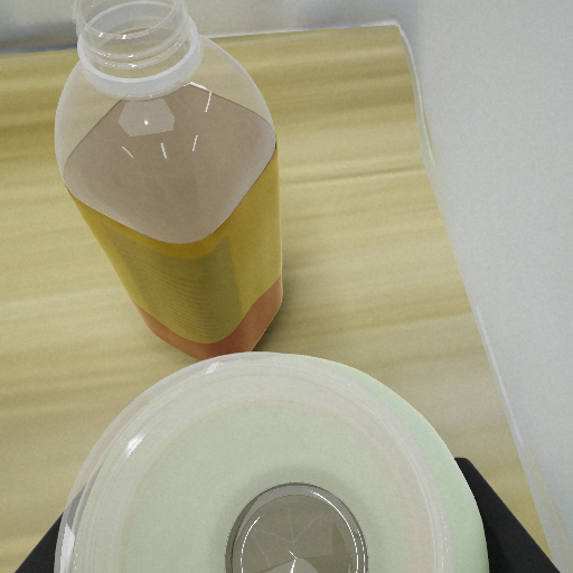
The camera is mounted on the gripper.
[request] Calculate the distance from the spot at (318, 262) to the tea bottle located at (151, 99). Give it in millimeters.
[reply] around 169 millimetres
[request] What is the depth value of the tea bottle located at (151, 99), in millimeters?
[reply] around 131 millimetres
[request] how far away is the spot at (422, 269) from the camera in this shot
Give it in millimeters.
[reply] around 287 millimetres
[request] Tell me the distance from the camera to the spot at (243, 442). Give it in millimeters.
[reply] around 157 millimetres
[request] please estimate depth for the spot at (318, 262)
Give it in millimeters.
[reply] around 289 millimetres
